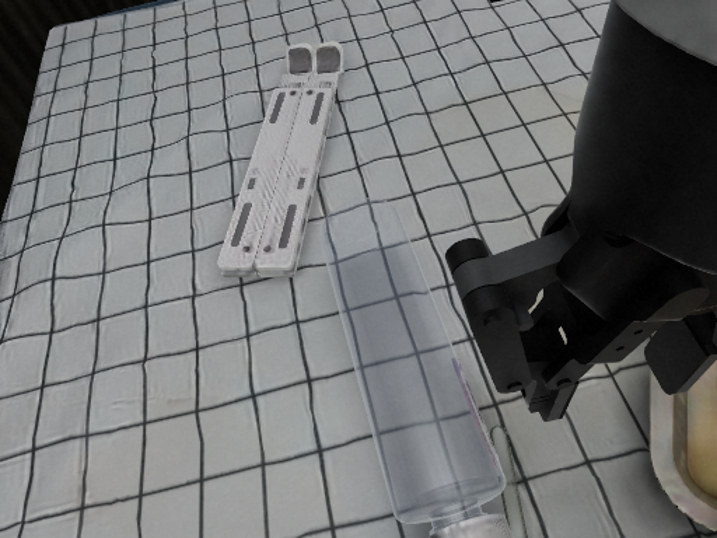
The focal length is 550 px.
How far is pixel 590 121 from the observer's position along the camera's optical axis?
0.402ft

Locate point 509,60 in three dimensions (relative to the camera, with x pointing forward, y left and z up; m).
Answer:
(0.546, -0.149, 0.206)

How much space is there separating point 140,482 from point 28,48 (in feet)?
2.17

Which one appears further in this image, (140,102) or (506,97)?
(140,102)

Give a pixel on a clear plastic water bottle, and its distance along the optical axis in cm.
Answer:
(390, 338), 31.8 cm

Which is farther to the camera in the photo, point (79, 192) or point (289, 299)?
point (79, 192)

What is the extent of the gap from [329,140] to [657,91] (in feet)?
1.42

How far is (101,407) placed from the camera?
38.3 cm

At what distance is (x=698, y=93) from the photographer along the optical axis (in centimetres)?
9.1

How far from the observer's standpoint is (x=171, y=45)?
2.129 feet

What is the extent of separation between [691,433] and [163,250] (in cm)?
40.3

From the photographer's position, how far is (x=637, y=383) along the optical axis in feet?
1.14

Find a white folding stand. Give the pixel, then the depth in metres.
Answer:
[291,188], 0.465 metres

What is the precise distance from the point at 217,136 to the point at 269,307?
21.3 cm

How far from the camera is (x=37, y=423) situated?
38.4 centimetres

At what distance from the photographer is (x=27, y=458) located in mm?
371

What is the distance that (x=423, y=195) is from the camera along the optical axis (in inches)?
18.07

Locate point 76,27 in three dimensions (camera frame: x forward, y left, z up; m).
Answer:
(0.699, 0.358, 0.306)

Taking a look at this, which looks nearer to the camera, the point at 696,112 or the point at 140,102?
the point at 696,112
